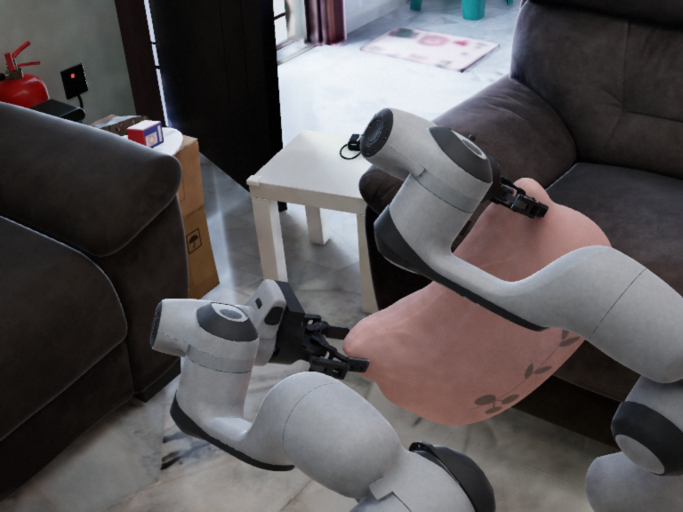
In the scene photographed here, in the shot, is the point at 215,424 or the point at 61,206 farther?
the point at 61,206

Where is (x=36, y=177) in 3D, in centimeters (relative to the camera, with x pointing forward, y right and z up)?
(187.6, -64.3, 16.6)

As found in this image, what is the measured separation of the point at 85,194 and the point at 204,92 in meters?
1.257

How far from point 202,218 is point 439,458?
4.949 feet

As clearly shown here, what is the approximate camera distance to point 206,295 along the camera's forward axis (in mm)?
2447

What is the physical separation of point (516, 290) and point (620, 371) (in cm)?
65.6

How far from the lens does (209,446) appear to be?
1.959 meters

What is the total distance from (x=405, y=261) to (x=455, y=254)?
29.5cm

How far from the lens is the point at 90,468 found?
192.1 cm

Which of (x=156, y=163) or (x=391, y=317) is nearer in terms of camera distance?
(x=391, y=317)

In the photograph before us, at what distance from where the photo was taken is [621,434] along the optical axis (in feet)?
3.468

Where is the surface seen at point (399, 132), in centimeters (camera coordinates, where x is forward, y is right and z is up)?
(112.5, 7.4, 15.7)

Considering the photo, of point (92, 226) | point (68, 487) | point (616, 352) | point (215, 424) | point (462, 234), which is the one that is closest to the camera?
point (616, 352)

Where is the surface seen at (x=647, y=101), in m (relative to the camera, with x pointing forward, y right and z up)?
(1.946, 0.671, 0.338)

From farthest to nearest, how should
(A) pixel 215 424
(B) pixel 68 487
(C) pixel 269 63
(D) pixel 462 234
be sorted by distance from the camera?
(C) pixel 269 63 → (B) pixel 68 487 → (D) pixel 462 234 → (A) pixel 215 424

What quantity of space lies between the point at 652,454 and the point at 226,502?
40.49 inches

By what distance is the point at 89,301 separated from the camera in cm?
177.2

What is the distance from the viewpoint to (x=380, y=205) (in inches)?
69.72

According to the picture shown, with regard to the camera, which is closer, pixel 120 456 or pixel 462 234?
pixel 462 234

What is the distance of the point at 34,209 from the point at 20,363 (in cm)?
35.5

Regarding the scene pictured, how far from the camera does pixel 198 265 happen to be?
7.864 feet

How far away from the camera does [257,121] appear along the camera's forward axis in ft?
8.817

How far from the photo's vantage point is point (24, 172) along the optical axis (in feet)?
6.231
